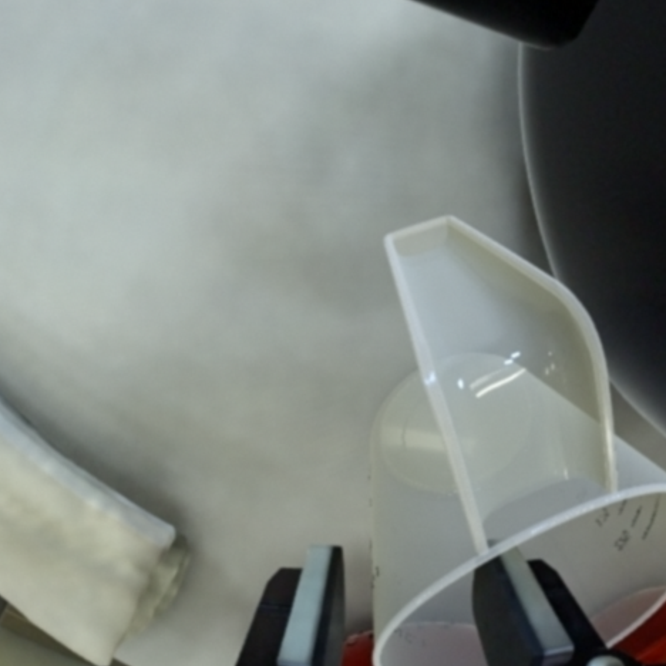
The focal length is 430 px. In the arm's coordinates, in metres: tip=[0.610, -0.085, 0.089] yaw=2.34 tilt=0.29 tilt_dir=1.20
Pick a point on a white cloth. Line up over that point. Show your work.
White cloth: at (27, 554)
Where the gripper would land: (374, 421)
Error right in the picture: about -0.154 m
Error up in the picture: about -0.064 m
Picture right, in the arm's axes = (cos(yaw), sin(yaw)) = (cos(2.34), sin(2.34)) = (-0.696, 0.718)
Picture up, in the arm's axes = (-sin(yaw), cos(yaw)) = (-0.718, -0.696)
Move = error right * picture right + error up * picture up = -0.154 * (-0.696, 0.718) + (-0.064) * (-0.718, -0.696) = (0.153, -0.066) m
Target = tip + move = (0.610, -0.085) + (0.153, -0.066) = (0.763, -0.151) m
Length of the move = sqrt(0.153^2 + (-0.066)^2) = 0.167 m
Lined up to begin with (within 0.02 m)? 0.167 >= 0.02, so no
